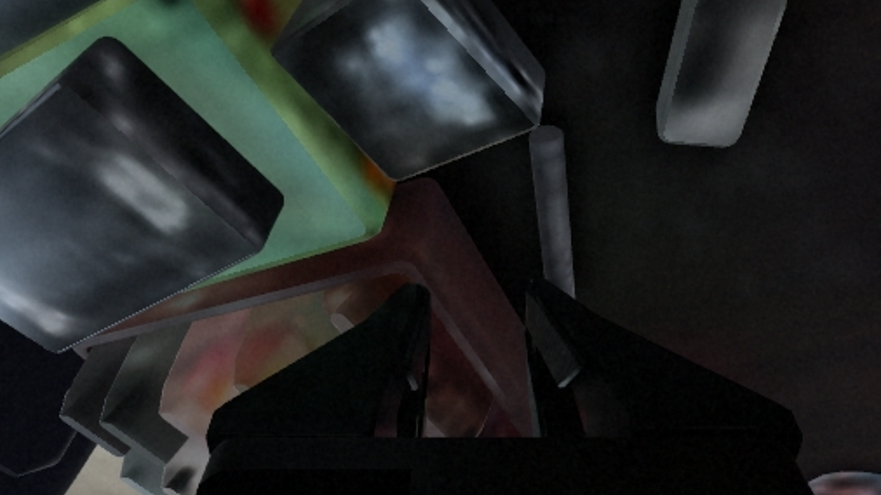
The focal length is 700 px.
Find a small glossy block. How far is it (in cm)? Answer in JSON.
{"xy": [368, 63], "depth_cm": 16.3}
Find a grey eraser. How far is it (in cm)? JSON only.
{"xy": [714, 53], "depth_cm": 16.7}
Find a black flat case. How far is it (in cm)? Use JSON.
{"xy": [82, 201], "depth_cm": 17.1}
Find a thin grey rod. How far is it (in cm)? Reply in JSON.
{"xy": [552, 208], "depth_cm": 21.3}
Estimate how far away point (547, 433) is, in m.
0.143
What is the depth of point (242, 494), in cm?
8.1
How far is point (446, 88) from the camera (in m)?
0.167
